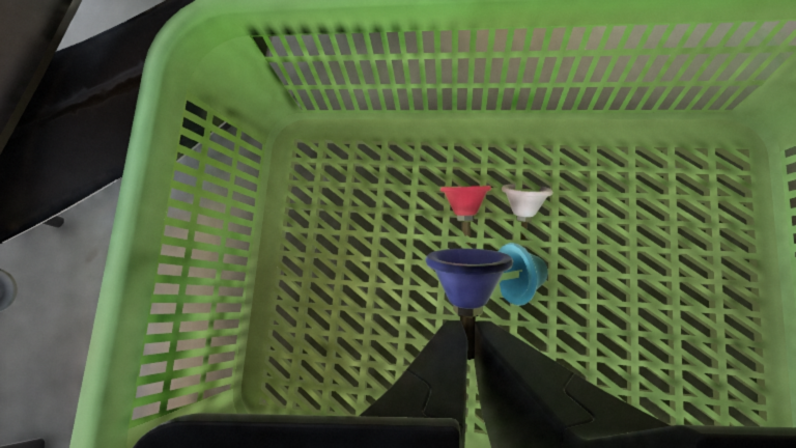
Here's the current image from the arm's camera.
Prompt: Please estimate the fingertips' distance from the green plastic basket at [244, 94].
Response: The green plastic basket lies roughly 14.6 cm from the fingertips.

Prompt: Is the blue flared cup at [532, 277] inside 3 cm of the manipulator's finger tips? True or false?
Response: False.

Prompt: L/R offset to the red flared cone at [465, 202] from the tips?
Response: The lateral move that lines the hand up with the red flared cone at [465, 202] is 0.8 cm to the right.

Prompt: In the wrist image, what vertical offset does the red flared cone at [465, 202] have from the end effector's pointing axis?
Response: Seen from the wrist camera, the red flared cone at [465, 202] sits off the gripper axis vertically, at 2.2 cm up.

Prompt: The white flared cone at [526, 210] is the target. How far do I shift sideways and vertically to align?
Response: Pointing the fingers straight at the white flared cone at [526, 210] calls for a shift of 3.5 cm to the right and 1.9 cm up.

Prompt: gripper pushed 3 cm where it points... still short of the red flared cone at [465, 202]? True or false?
Response: True.

